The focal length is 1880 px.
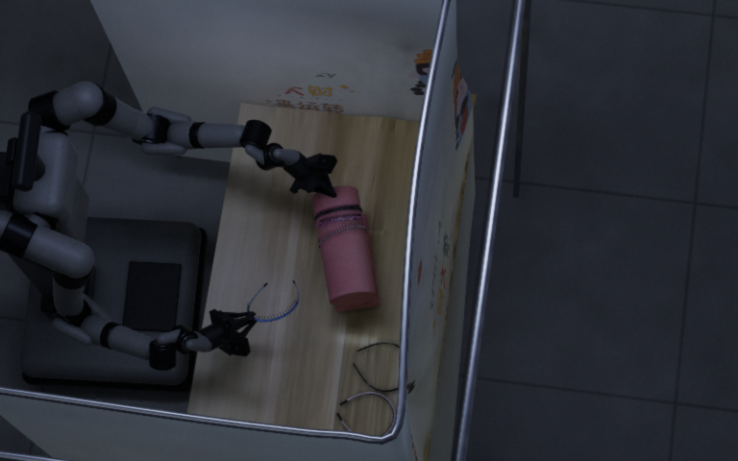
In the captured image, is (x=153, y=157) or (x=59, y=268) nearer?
(x=59, y=268)

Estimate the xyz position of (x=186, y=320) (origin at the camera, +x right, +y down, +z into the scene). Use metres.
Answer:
(-0.512, 0.252, 5.270)

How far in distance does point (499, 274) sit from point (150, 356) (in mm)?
1409

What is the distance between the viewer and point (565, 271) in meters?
5.431

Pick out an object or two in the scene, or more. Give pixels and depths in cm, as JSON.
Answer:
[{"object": "pink headband display stand", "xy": [347, 265], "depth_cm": 448.2}]

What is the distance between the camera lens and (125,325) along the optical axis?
525.4cm

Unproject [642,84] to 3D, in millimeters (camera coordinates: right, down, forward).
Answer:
(815, -437, 5591)

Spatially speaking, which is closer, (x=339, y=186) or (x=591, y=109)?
(x=339, y=186)

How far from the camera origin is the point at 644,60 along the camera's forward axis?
5.613 metres

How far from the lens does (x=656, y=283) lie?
212.76 inches

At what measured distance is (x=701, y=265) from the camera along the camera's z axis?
541.3 cm

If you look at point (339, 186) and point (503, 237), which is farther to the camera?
point (503, 237)

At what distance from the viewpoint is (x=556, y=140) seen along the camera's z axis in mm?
5552

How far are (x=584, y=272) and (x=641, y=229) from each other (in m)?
0.212

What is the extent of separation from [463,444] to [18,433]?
7.498 feet

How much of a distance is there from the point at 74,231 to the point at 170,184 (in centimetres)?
108.0

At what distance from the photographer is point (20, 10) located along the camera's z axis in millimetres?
5778

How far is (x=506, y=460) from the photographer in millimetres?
5275
